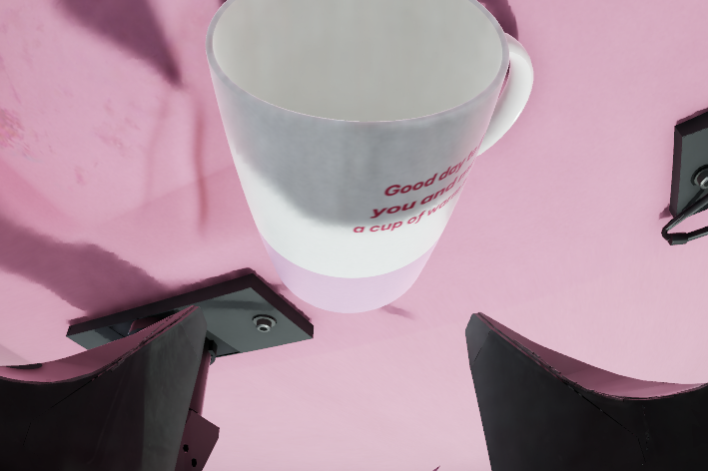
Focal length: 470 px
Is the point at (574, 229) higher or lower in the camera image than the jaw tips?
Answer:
In the camera image, the point at (574, 229) appears higher than the jaw tips.
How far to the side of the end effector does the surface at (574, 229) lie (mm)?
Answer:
Approximately 136mm to the right.
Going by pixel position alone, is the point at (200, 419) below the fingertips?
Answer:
Yes.
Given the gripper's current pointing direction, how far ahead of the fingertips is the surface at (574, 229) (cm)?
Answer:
Roughly 10cm ahead of the tips.
